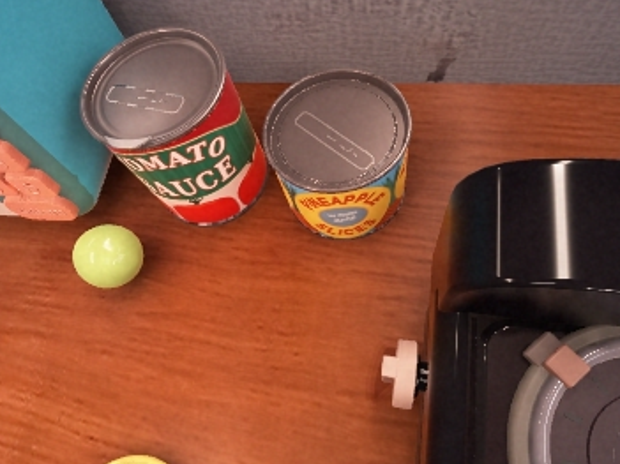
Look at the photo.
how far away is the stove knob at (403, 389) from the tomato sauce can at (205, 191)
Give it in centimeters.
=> ~13.1 centimeters
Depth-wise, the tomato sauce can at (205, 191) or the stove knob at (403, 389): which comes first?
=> It looks like the stove knob is nearer.
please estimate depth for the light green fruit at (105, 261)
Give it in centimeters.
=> The light green fruit at (105, 261) sits about 21.7 centimeters away.
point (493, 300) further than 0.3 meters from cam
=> Nope.
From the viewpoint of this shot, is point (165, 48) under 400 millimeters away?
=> Yep.
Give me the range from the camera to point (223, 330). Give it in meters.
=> It's 0.224 meters away.
